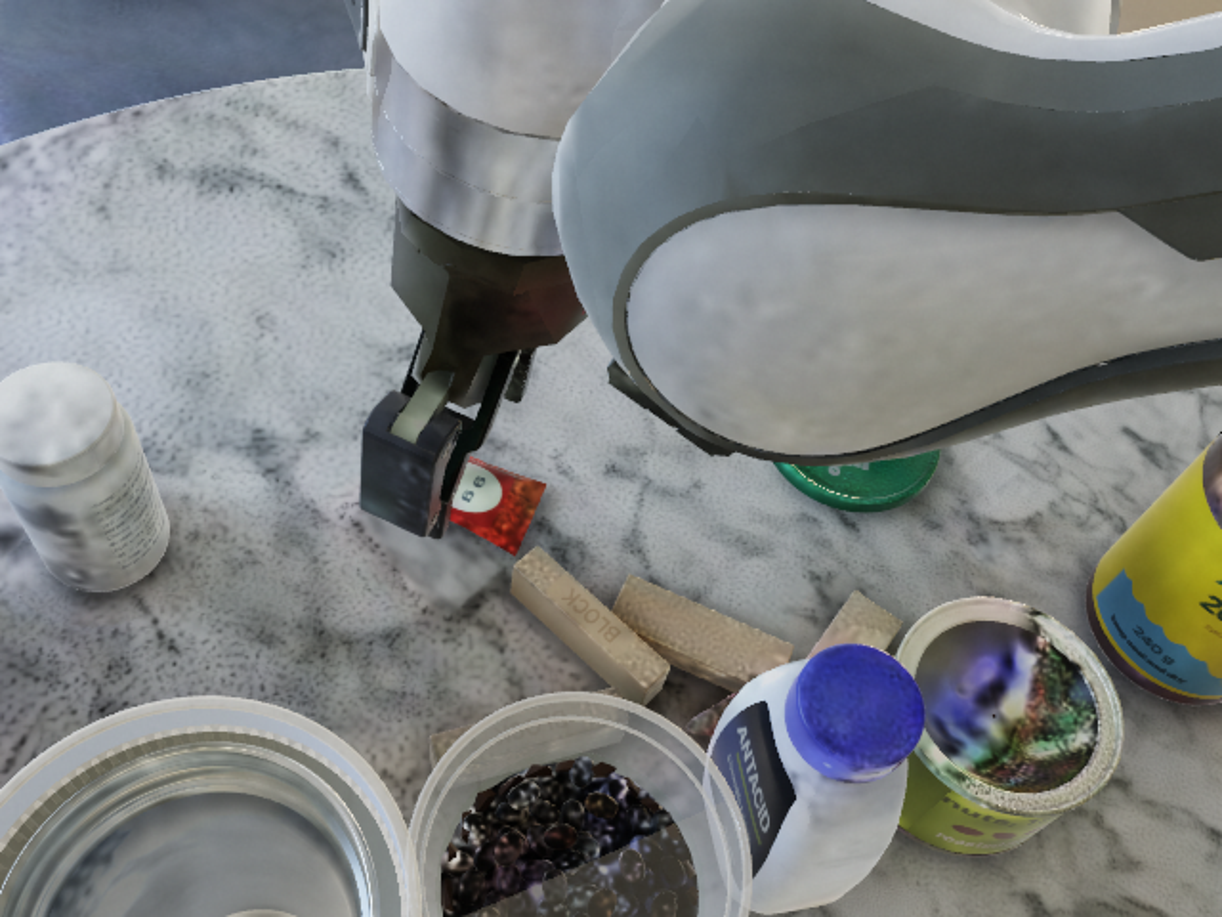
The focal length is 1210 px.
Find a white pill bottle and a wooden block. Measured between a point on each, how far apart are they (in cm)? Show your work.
White pill bottle: pixel (113, 545), depth: about 47.0 cm
Wooden block: pixel (550, 598), depth: about 49.1 cm
Difference across the image: about 17.0 cm
Depth difference = 49.1 - 47.0 = 2.1 cm
Straight-line distance = sqrt(difference across the image^2 + depth difference^2) = sqrt(17.0^2 + 2.1^2) = 17.1 cm
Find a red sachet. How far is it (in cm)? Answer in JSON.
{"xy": [503, 497], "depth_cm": 53.6}
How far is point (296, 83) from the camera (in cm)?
67.4
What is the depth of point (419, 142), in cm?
32.8
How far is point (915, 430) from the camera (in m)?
0.228
